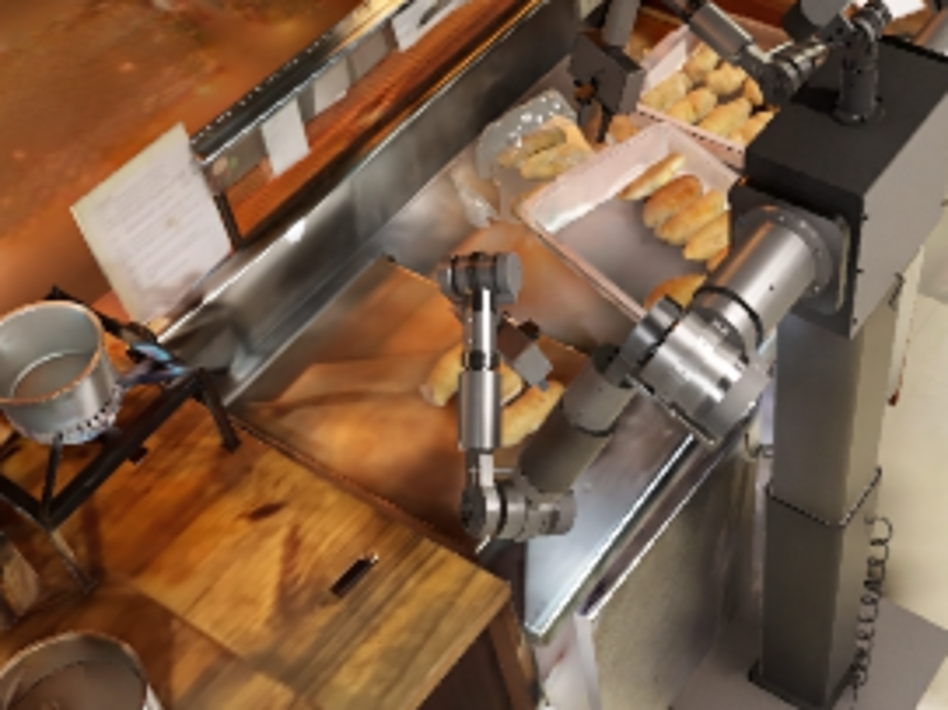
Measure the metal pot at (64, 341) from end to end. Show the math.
True size ~ 18.9 cm
Edge pixels: (2, 318), (97, 413)
Size in pixels = sqrt((97 - 2)**2 + (413 - 318)**2) = 134 px
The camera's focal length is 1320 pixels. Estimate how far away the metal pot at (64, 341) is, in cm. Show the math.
Distance from the camera = focal length * true size / size in pixels = 1320 * 18.9 / 134 = 186.2 cm
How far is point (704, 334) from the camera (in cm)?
151.4
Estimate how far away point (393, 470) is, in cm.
208.9
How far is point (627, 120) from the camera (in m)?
2.61
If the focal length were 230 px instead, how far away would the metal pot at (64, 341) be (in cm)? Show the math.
Distance from the camera = focal length * true size / size in pixels = 230 * 18.9 / 134 = 32.4 cm
